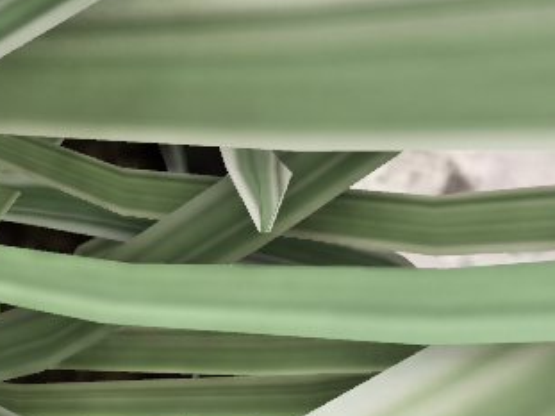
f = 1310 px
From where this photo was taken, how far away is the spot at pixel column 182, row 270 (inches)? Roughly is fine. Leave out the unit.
4

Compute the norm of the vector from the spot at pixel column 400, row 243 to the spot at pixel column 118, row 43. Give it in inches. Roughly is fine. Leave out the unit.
1

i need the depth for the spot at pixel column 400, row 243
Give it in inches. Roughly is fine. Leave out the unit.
4

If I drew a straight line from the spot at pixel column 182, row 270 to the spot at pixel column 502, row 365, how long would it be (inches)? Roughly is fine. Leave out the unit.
1

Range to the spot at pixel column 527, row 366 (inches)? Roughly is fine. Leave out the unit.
3

